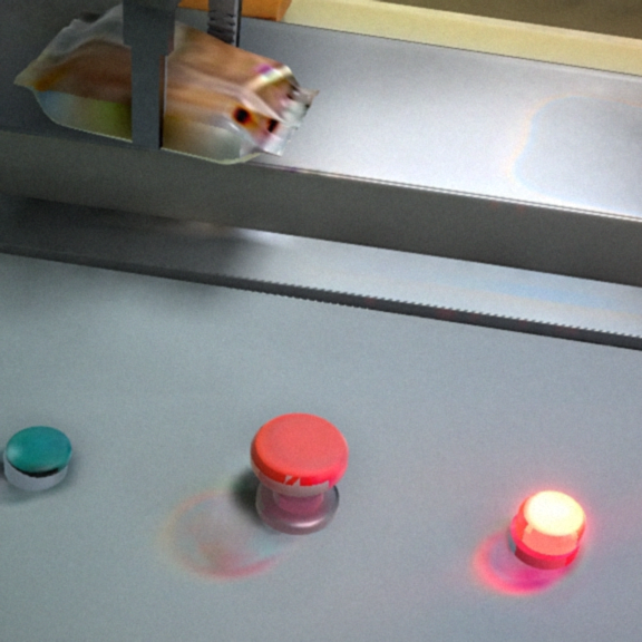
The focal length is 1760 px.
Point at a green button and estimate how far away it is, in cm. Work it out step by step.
Pixel: (39, 443)
Edge pixels: (5, 451), (71, 451)
Size in pixels = 71 − 5 = 66 px
Physical size ≈ 2.5 cm
Depth = focal length × physical size ÷ size in pixels = 1760 × 2.5 ÷ 66 = 66.7 cm
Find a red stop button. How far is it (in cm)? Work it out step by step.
Pixel: (307, 447)
Edge pixels: (249, 455), (348, 455)
Size in pixels = 348 − 249 = 99 px
Physical size ≈ 3.8 cm
Depth = focal length × physical size ÷ size in pixels = 1760 × 3.8 ÷ 99 = 67.6 cm
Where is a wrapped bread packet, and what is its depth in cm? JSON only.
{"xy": [213, 89], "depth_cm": 71.6}
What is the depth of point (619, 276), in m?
0.814
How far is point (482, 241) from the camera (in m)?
0.809
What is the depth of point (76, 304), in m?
0.770
